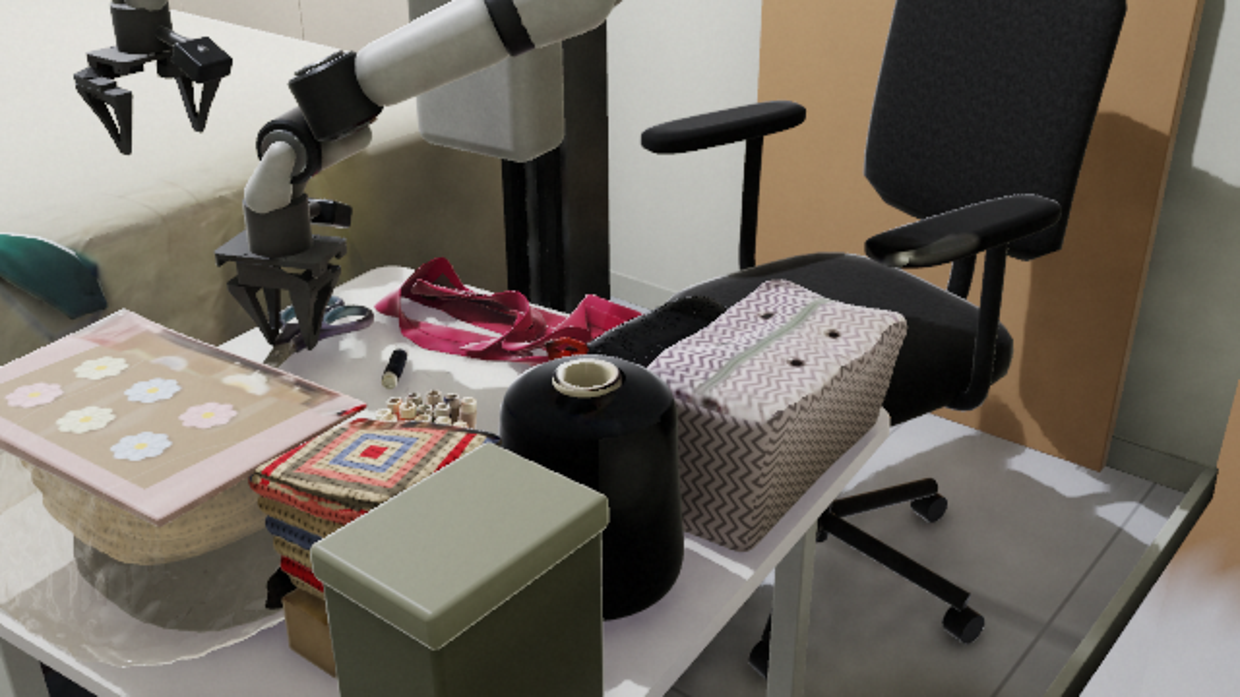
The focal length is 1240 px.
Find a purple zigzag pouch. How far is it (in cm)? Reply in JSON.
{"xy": [779, 397], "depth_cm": 84.5}
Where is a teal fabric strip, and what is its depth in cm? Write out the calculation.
Pixel: (43, 262)
Edges: (37, 298), (67, 247)
Size in pixels = sqrt((67 - 37)^2 + (298 - 247)^2) = 59 px
Actual size ≈ 6.8 cm
Depth = focal length * actual size / size in pixels = 1240 * 6.8 / 59 = 142.9 cm
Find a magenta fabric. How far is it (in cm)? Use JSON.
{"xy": [485, 314], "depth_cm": 125.6}
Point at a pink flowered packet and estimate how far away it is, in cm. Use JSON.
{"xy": [155, 428], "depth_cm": 81.2}
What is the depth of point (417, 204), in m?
1.80
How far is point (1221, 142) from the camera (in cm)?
201.1
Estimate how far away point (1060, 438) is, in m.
2.35
